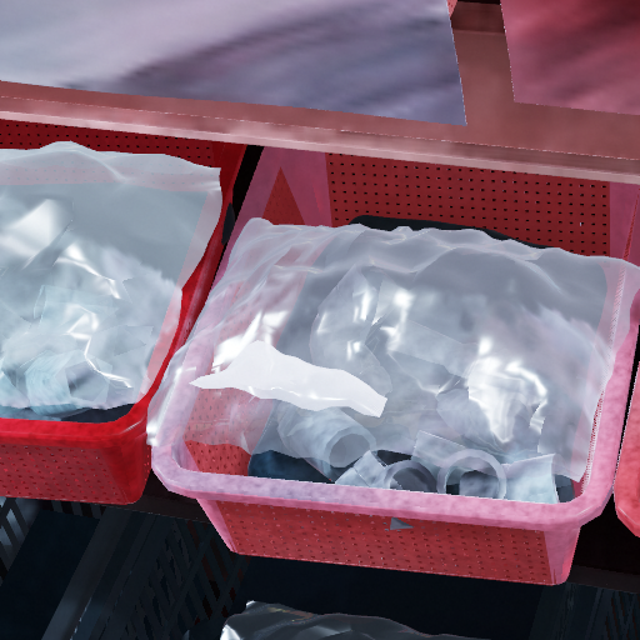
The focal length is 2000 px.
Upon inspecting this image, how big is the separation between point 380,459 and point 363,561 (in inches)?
2.64

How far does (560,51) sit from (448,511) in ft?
1.116

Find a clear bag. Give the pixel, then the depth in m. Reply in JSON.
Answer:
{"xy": [283, 356], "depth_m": 1.166}

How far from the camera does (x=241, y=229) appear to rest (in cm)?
136.5

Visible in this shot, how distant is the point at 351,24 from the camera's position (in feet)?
3.016

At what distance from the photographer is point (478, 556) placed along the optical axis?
4.042 feet

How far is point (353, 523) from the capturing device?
1226mm

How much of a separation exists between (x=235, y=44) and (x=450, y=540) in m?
0.394

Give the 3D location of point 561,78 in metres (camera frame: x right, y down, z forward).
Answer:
(0.113, -0.113, 0.937)

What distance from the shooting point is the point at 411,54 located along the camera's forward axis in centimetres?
92.4

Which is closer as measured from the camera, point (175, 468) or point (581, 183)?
point (175, 468)

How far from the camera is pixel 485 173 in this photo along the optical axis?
141.6 cm

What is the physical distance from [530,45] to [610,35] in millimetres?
40

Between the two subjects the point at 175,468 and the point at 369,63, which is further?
the point at 175,468

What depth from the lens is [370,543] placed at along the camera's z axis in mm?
1244

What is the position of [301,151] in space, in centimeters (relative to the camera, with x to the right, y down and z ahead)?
(-1.3, -12.1, 144.0)

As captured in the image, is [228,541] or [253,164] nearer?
[228,541]

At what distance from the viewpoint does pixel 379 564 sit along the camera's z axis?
1266 millimetres
